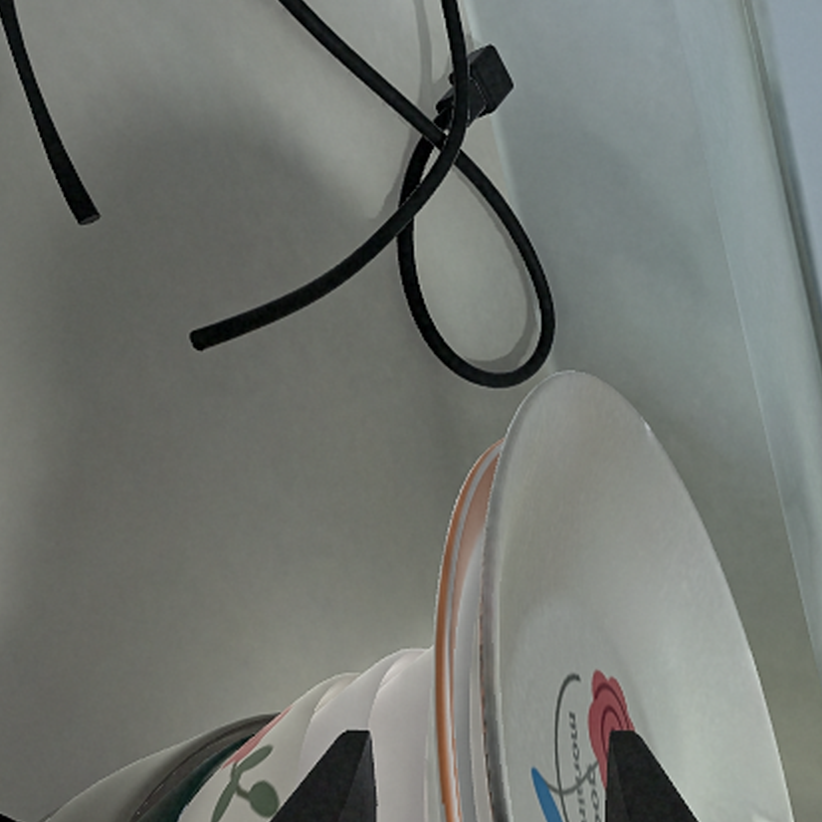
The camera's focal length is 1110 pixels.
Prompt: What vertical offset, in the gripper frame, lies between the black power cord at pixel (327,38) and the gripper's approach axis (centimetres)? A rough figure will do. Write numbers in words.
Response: up two centimetres

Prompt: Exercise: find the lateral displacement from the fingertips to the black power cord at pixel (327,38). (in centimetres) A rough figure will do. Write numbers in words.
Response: left seven centimetres

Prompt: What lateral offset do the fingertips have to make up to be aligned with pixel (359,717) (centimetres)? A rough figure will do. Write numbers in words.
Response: left three centimetres

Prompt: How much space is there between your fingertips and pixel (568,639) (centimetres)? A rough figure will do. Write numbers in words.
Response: fourteen centimetres

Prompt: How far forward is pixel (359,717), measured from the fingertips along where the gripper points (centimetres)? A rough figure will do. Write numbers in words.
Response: eight centimetres

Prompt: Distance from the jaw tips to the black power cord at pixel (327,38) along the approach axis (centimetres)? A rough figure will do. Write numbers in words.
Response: thirty-six centimetres

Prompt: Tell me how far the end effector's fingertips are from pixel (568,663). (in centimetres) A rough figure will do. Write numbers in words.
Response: fourteen centimetres

